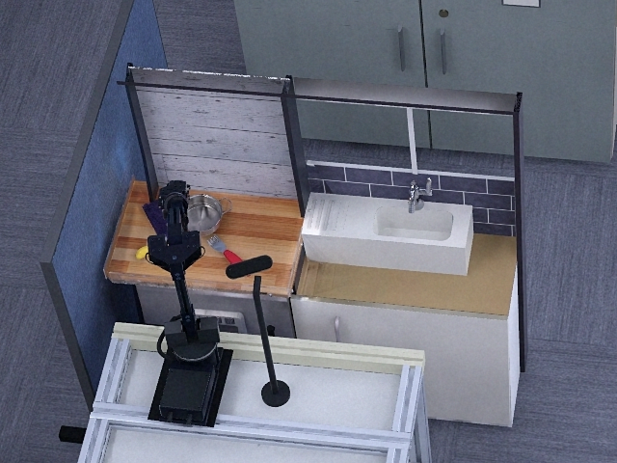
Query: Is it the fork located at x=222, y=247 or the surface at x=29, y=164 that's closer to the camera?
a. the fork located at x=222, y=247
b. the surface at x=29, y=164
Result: a. the fork located at x=222, y=247
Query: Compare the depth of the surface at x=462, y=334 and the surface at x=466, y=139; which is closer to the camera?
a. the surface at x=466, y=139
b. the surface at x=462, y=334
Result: b. the surface at x=462, y=334
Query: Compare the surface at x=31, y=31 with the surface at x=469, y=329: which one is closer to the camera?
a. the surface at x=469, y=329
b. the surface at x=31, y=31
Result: a. the surface at x=469, y=329
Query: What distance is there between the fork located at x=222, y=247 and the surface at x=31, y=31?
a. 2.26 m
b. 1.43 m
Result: b. 1.43 m
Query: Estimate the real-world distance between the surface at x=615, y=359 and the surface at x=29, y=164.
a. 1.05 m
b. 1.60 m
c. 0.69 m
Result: b. 1.60 m
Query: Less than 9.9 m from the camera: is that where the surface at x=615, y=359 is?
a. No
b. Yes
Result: b. Yes
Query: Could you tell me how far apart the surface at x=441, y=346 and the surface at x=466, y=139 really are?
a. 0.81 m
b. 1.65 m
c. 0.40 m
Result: a. 0.81 m
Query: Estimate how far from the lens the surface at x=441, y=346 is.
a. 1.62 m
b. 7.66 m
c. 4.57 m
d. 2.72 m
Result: c. 4.57 m
